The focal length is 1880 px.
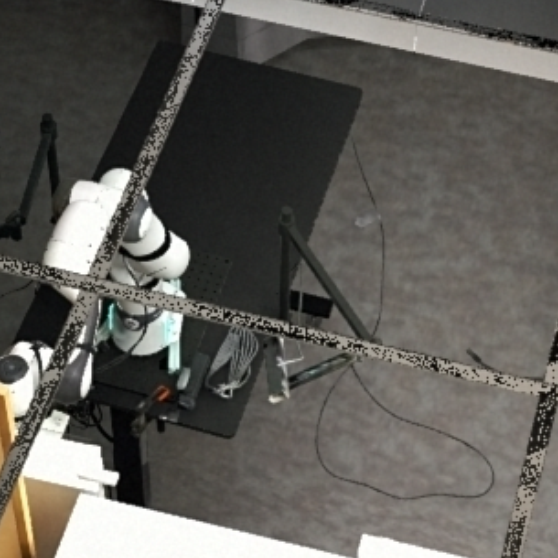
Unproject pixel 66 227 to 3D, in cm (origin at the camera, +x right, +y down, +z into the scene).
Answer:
(-43.7, -10.5, 387.0)

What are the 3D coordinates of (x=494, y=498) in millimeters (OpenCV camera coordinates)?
(632, 643, 5487)

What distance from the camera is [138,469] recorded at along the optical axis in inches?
191.76

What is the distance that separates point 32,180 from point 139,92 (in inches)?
29.69

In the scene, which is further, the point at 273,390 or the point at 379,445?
the point at 379,445

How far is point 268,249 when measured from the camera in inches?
189.73

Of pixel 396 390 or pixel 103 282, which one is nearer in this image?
pixel 103 282

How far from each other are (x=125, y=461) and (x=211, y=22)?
7.468 ft

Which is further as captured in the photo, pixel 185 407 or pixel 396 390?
pixel 396 390

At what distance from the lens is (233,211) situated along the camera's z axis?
16.062 ft

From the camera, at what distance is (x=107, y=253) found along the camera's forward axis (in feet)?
8.185

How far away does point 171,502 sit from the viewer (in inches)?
214.98

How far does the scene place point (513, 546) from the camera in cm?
222.7

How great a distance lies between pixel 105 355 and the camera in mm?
4582

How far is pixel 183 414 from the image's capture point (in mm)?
4496

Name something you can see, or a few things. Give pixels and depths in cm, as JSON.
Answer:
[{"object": "tied grey cable", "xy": [225, 348], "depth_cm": 460.8}]

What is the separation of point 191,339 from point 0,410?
1543mm

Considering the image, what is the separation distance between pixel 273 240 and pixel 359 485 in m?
1.004
